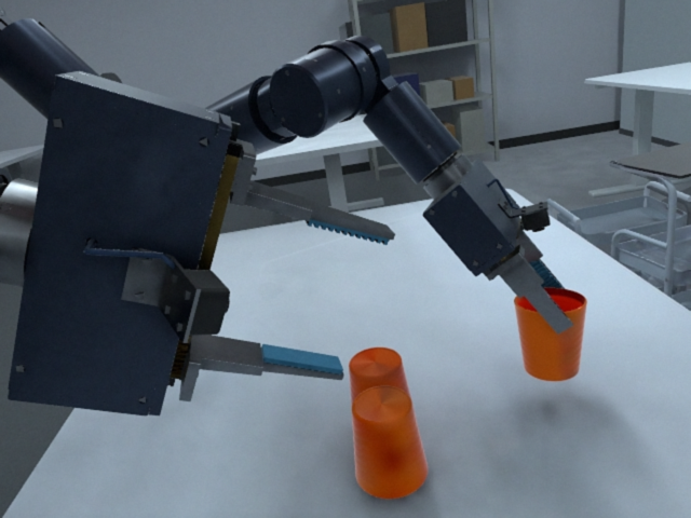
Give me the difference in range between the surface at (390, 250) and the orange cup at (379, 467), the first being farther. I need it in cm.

55.7 cm

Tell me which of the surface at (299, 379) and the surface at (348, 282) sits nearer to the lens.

the surface at (299, 379)

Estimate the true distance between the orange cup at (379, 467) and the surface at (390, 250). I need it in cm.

59.4 cm

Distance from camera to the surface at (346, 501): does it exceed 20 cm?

yes

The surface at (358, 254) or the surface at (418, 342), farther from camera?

the surface at (358, 254)

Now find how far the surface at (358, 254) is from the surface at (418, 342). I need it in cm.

35.5 cm

